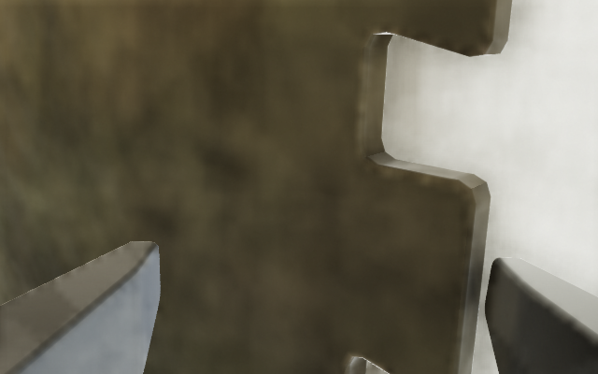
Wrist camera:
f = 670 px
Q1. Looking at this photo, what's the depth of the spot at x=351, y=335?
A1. around 121 mm

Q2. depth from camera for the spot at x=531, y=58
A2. around 121 mm

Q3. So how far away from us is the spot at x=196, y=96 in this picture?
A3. around 135 mm

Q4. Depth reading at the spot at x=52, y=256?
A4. around 181 mm

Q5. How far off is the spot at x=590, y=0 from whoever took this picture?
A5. around 113 mm

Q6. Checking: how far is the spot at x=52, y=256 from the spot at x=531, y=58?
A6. around 131 mm

